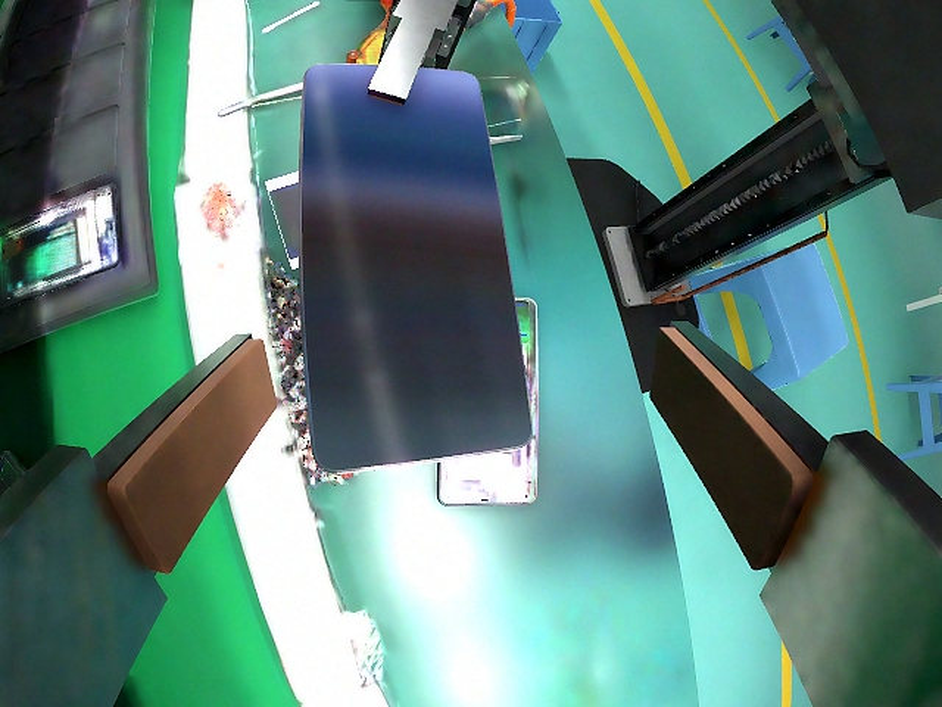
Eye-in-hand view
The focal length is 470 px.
Query: Along the approach vector, what's the offset from the TCP to the long white strip near (227, 80)?
Result: 351 millimeters
Query: Along the approach vector, what's the offset from the TCP to the open phone near (83, 248)?
Result: 227 millimeters
Query: Along the approach vector, what's the offset from the TCP to the surface at (474, 687)?
Result: 108 millimeters
